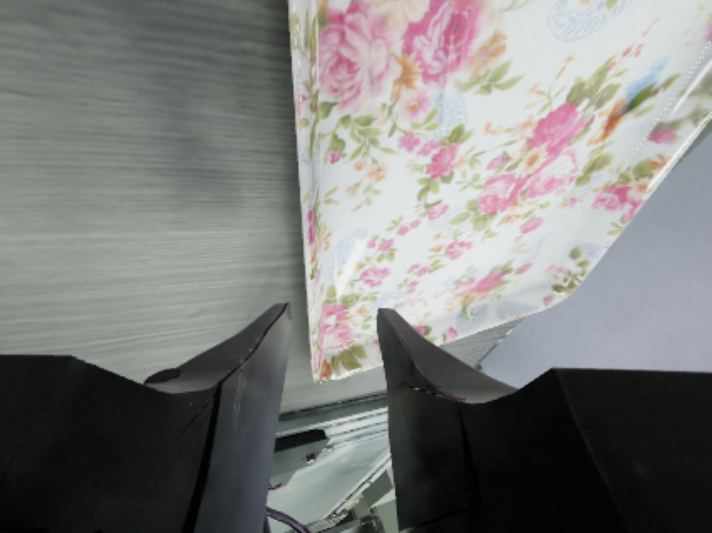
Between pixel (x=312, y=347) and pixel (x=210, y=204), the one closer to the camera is pixel (x=210, y=204).
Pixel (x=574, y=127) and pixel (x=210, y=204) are 175 mm apart.
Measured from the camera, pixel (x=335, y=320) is 254 mm away.
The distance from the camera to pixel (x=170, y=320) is 199 mm.
